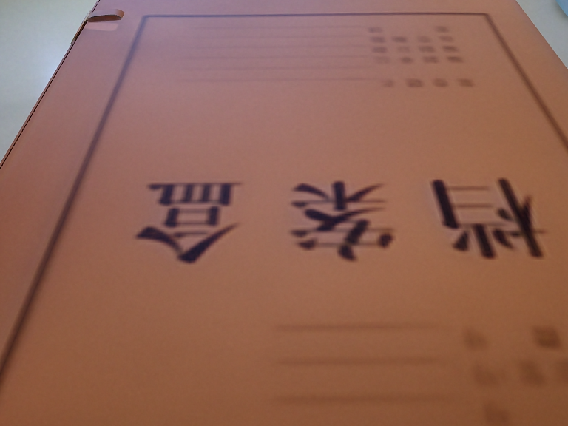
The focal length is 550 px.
[request] I'm checking: point <357, 302> further than 0.06 m from the camera? Write 1 for yes and 0 for no.
[reply] 1
[request] Guess how far point <305, 141> is from the lens. In meters, please. Just the number.
[reply] 0.196
[request] camera to point <184, 25> distance pls
In meters, please. Just the number.
[reply] 0.263
